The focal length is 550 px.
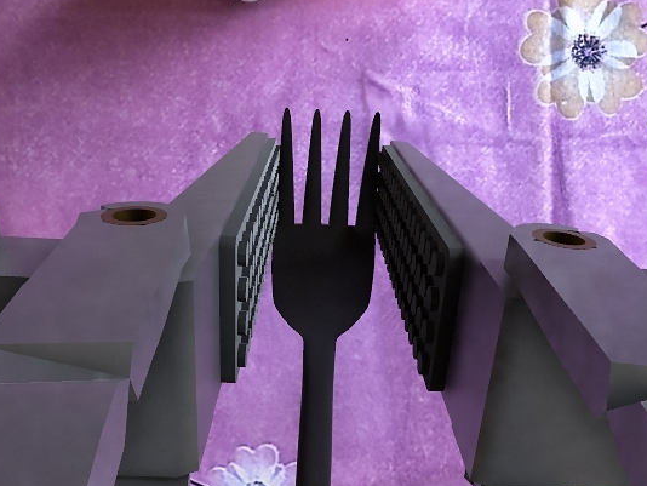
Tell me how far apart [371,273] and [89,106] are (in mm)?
195

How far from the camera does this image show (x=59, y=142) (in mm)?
271

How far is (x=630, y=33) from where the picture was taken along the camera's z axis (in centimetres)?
27.6

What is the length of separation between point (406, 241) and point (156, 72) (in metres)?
0.222

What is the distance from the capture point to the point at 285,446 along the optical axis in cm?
27.7

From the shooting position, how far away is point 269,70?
0.272 meters

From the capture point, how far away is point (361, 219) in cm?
13.5

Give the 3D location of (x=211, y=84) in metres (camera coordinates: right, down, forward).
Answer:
(-0.054, -0.077, 0.272)

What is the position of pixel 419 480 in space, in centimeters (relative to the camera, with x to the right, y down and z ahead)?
(4.9, 12.2, 27.9)

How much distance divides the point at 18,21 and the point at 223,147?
0.113 metres

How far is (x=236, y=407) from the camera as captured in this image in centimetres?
27.6

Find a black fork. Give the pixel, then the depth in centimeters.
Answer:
[342,270], 14.2 centimeters

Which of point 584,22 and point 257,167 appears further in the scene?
point 584,22

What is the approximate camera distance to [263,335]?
0.275 meters

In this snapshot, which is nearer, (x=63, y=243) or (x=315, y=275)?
(x=63, y=243)

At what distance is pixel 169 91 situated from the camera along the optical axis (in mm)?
271

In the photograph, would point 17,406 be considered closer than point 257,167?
Yes
